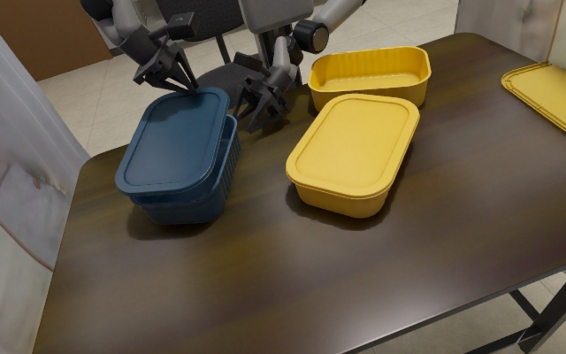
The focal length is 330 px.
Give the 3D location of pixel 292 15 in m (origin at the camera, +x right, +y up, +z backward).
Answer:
(0.022, 0.386, -0.800)

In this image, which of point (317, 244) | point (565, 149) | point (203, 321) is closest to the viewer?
point (203, 321)

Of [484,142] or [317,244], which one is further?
[484,142]

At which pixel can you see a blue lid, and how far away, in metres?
[179, 126], 0.596 metres

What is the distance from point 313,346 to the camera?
0.41 meters

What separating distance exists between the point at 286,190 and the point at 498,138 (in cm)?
38.1

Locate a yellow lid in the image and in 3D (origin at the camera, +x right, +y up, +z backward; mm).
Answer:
[370,127], at (148, 84, -570)

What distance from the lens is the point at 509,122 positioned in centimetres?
60.3

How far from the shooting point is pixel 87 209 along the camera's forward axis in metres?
0.67

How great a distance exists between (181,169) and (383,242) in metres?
0.33

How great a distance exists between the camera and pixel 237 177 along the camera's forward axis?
64.7cm

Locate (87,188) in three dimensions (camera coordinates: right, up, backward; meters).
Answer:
(-0.420, -0.024, -0.719)

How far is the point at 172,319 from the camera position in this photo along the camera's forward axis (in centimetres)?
46.7

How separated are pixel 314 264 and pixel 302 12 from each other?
2.003ft

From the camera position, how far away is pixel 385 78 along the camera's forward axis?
78.2cm

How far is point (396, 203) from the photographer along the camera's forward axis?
52.8 cm

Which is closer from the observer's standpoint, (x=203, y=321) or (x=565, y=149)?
(x=203, y=321)

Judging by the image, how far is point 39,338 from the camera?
1.599ft

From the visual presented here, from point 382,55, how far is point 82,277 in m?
0.74
